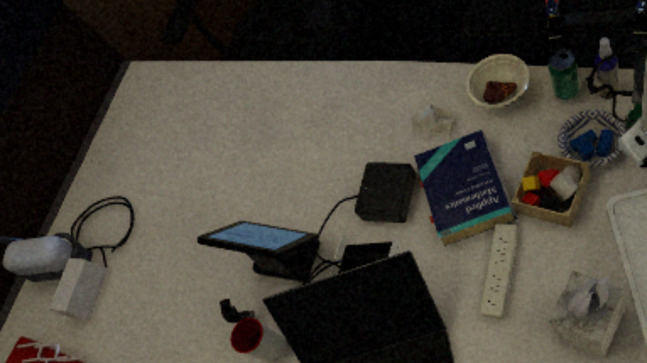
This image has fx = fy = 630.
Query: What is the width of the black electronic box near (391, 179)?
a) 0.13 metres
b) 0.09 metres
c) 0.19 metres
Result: a
